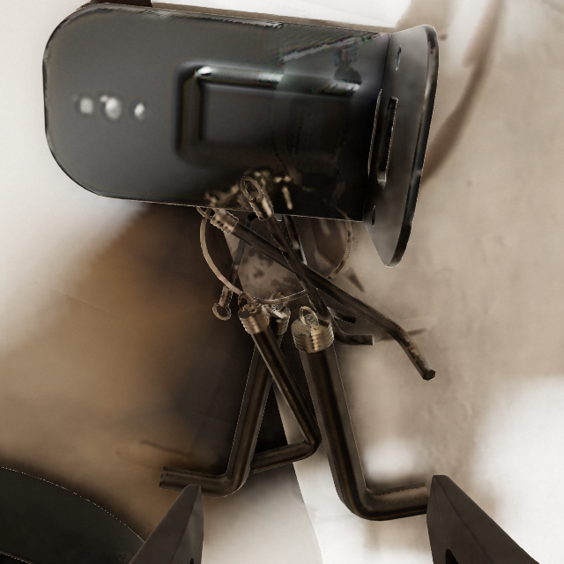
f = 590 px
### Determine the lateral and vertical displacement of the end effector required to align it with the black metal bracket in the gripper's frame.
left by 0.025 m, then up by 0.075 m

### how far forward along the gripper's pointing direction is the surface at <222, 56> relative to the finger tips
0.041 m

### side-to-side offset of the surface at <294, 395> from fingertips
left by 0.004 m

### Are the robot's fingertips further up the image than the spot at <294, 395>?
no

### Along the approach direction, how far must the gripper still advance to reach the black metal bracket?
0.043 m

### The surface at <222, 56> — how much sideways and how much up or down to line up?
left by 0.020 m, then up by 0.089 m

